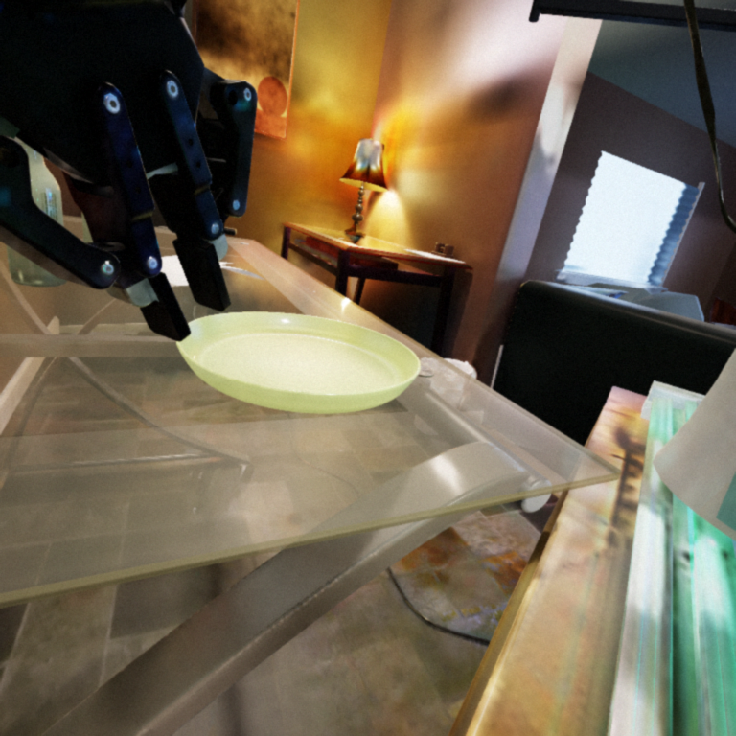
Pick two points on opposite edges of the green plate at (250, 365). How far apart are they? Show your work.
Physical size ≈ 17.8 cm
Edges: (178, 348), (414, 377)
Size in the image = sqrt((414 - 178)^2 + (377 - 348)^2) = 238 px
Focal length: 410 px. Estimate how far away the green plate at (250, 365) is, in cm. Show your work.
Distance from the camera = focal length * physical size / size in the image = 410 * 17.8 / 238 = 30.7 cm
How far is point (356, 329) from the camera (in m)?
0.405
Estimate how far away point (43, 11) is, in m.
0.115
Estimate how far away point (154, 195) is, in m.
0.191
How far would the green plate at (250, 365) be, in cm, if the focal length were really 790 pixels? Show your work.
Distance from the camera = focal length * physical size / size in the image = 790 * 17.8 / 238 = 59.1 cm
